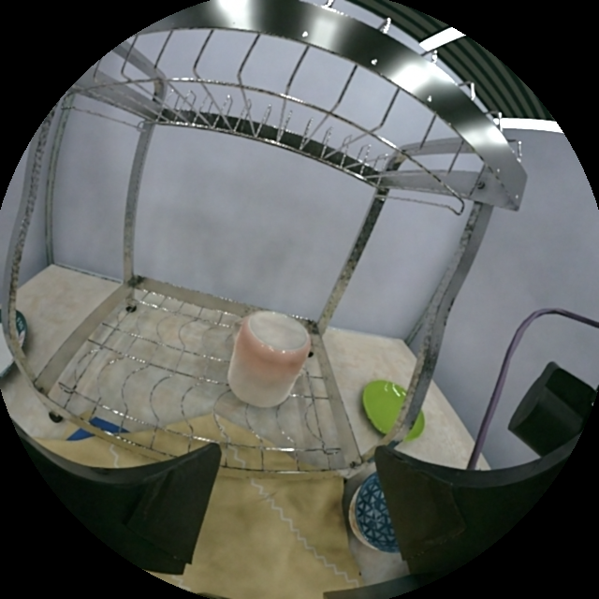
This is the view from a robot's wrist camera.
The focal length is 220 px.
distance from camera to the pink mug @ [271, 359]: 20.1 centimetres
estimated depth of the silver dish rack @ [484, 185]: 11.0 centimetres
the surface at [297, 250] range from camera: 48.8 centimetres
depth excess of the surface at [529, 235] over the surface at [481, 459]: 5.8 centimetres
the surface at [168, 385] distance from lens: 25.5 centimetres
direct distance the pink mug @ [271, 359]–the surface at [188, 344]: 21.9 centimetres
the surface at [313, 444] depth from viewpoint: 26.0 centimetres
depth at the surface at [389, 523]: 14.8 centimetres
